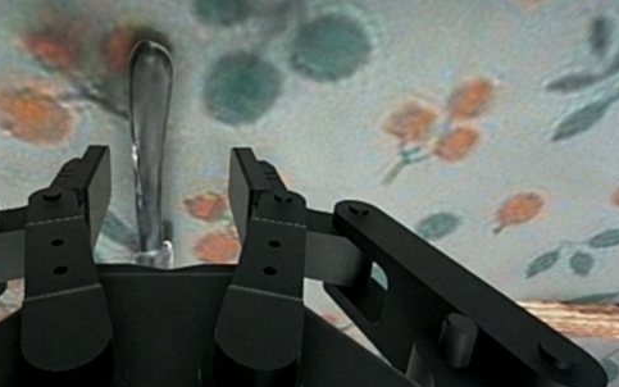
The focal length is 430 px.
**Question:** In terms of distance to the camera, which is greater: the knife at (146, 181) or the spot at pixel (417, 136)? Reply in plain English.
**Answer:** For the knife at (146, 181) versus the spot at pixel (417, 136), the deeper object is the spot at pixel (417, 136).

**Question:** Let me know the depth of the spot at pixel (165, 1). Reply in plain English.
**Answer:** The spot at pixel (165, 1) lies at roughly 0.137 m from the camera.

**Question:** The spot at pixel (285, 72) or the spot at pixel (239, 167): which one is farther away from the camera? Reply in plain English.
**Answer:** For the spot at pixel (285, 72) versus the spot at pixel (239, 167), the deeper object is the spot at pixel (285, 72).

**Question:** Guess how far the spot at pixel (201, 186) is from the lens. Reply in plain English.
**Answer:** From the look of it, the spot at pixel (201, 186) is 0.200 m from the camera.

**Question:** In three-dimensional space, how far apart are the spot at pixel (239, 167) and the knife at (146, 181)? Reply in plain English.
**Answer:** The distance separating the spot at pixel (239, 167) and the knife at (146, 181) is roughly 0.057 m.

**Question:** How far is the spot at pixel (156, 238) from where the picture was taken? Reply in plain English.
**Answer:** In camera coordinates, the spot at pixel (156, 238) has a depth of 0.195 m.

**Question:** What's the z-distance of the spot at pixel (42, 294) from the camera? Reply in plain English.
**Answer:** The photo places the spot at pixel (42, 294) at a depth of 0.063 m.

